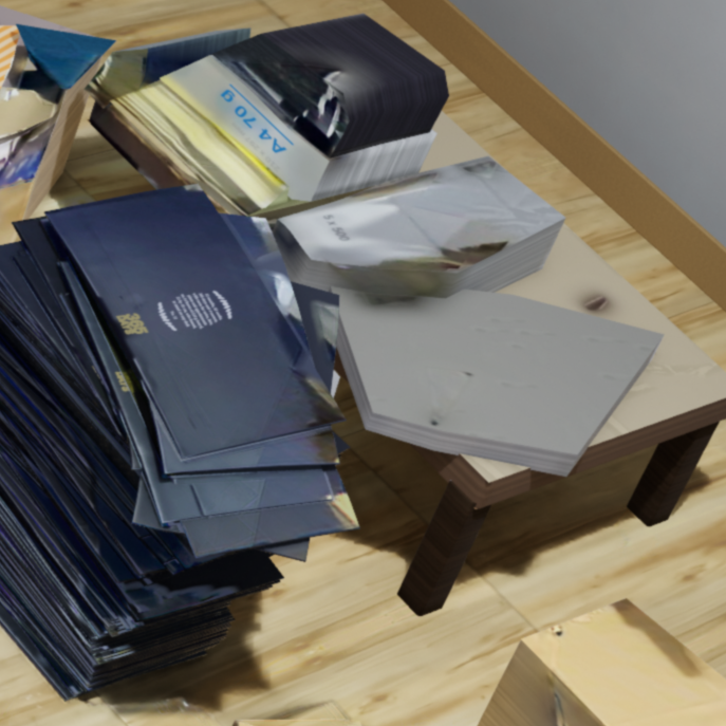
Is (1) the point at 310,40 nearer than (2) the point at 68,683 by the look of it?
No

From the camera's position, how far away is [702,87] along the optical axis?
178.82 inches

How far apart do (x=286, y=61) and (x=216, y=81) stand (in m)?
0.120

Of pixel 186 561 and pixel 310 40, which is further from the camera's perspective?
pixel 310 40

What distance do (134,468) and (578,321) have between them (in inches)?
29.93

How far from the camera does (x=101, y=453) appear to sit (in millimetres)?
3547

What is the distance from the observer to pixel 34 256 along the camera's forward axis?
3.672 meters

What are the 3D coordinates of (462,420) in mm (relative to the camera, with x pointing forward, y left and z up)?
(3731, -118, -68)

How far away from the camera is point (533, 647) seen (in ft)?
11.703

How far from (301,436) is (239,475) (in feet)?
0.290

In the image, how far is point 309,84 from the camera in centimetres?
387.8

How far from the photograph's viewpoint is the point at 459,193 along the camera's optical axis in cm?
401.4

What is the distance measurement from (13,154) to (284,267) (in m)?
0.534

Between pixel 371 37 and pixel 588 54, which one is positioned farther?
pixel 588 54

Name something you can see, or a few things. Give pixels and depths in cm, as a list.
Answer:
- wrapped reams (350, 247): 386.5 cm
- dark blue folder (234, 483): 342.5 cm

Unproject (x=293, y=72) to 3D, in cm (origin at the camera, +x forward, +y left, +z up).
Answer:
(388.9, 8.7, 36.1)

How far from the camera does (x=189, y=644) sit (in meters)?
3.592

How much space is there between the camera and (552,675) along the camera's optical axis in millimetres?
3547
